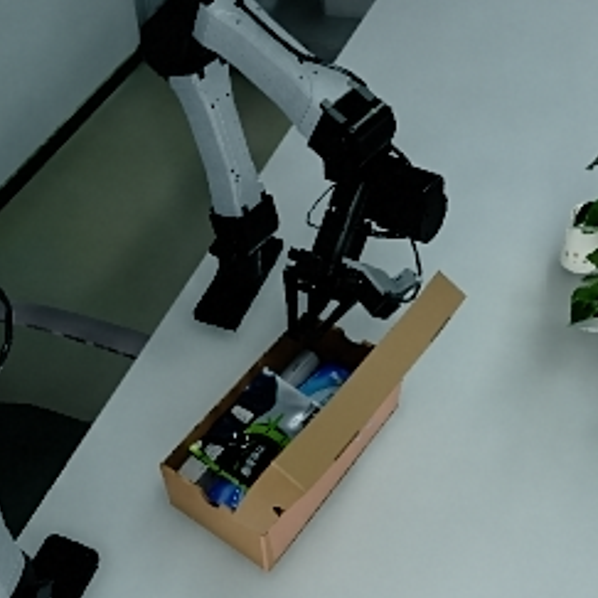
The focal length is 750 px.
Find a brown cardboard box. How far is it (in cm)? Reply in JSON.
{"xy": [311, 456], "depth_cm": 67.1}
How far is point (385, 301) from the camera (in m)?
0.812
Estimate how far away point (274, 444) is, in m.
0.890
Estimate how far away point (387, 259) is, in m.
1.167
